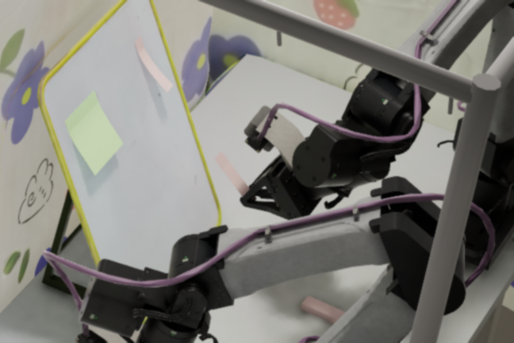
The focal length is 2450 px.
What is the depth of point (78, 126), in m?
2.87
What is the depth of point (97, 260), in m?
2.89
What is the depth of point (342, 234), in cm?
250.6
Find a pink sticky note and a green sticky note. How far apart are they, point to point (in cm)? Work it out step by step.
Pink sticky note: at (232, 172), depth ≈ 304.0 cm
Green sticky note: at (102, 144), depth ≈ 289.3 cm
Gap across the image ≈ 15.9 cm
Depth gap = 304.0 − 289.3 = 14.7 cm
Distance = √(gap across the image² + depth gap²) = √(15.9² + 14.7²) = 21.7 cm
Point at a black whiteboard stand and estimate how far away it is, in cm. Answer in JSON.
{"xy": [69, 206], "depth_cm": 294.8}
